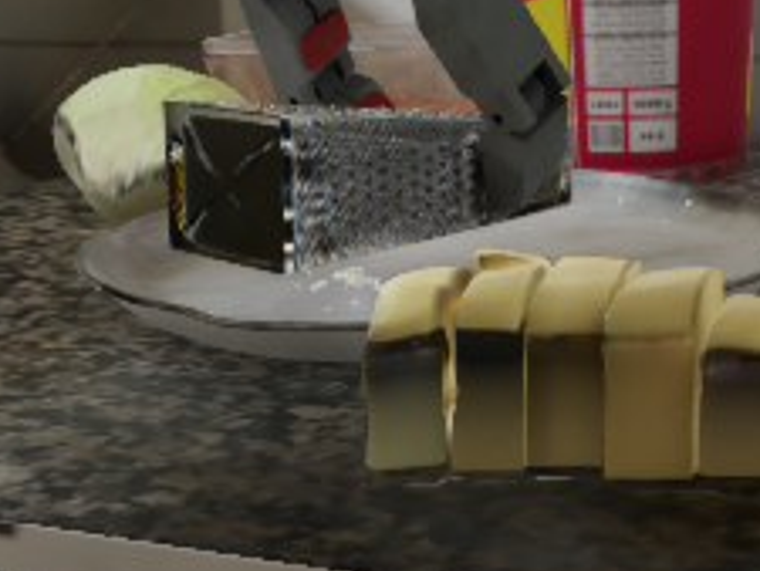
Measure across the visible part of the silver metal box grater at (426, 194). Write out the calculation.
Actual span ≈ 19.1 cm
Edge pixels: (165, 184), (570, 201)
Span in the image = √((570 - 165)² + (201 - 184)²) = 405 px
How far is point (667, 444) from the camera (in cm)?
52.4
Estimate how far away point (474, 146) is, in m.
0.745
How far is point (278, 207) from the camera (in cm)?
67.7
